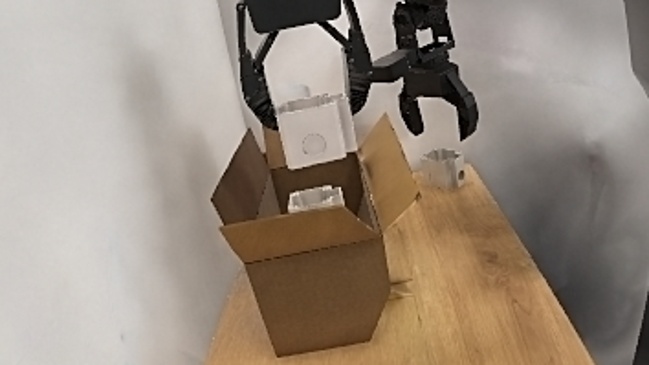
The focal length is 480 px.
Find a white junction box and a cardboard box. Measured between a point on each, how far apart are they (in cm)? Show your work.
White junction box: at (308, 140), depth ≈ 43.3 cm
Cardboard box: at (325, 270), depth ≈ 47.1 cm
Offset across the image ≈ 12.2 cm
Depth offset = 47.1 - 43.3 = 3.8 cm
Total distance = sqrt(offset across the image^2 + depth offset^2) = sqrt(12.2^2 + 3.8^2) = 12.8 cm
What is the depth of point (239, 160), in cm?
55.6
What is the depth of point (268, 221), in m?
0.40
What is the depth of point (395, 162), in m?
0.55
